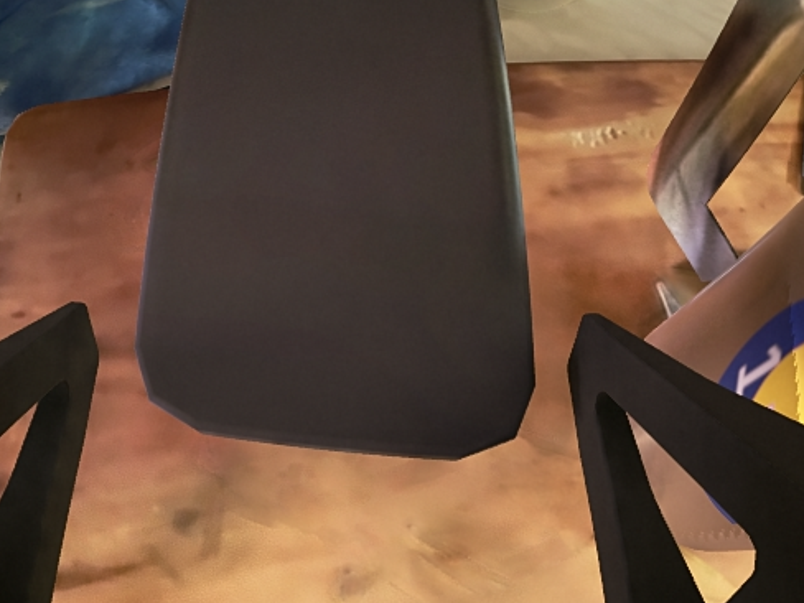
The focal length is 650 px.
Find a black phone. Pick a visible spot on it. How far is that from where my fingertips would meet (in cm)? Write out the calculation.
Where the fingertips would meet: pixel (334, 339), depth ~ 11.4 cm
Black phone: pixel (404, 300), depth ~ 12.0 cm
Forward = object depth - fingertip depth = 12.0 - 11.4 = 0.6 cm
Right of the fingertips ~ 1.3 cm
Down from the fingertips ~ -0.6 cm
Total distance = sqrt(forward**2 + right**2 + down**2) = sqrt(0.6**2 + 1.3**2 + (-0.6)**2) = 1.6 cm
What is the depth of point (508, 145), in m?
0.130
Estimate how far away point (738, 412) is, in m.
0.069
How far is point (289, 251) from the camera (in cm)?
12.5
